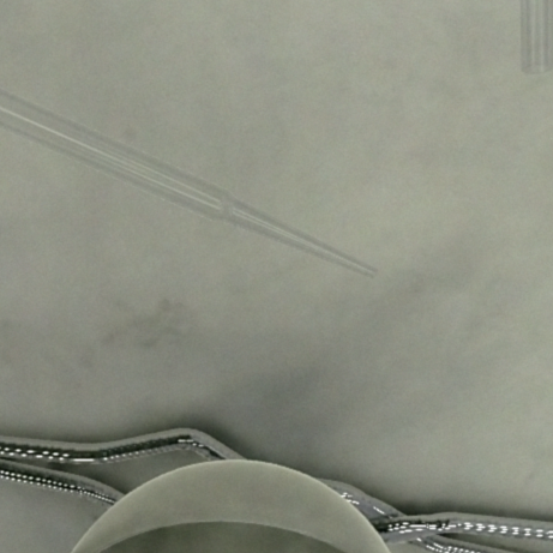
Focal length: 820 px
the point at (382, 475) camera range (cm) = 21.2
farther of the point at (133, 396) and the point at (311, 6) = point at (133, 396)
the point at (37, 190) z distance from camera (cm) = 17.9
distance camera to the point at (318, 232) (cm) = 18.1
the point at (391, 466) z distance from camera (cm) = 21.0
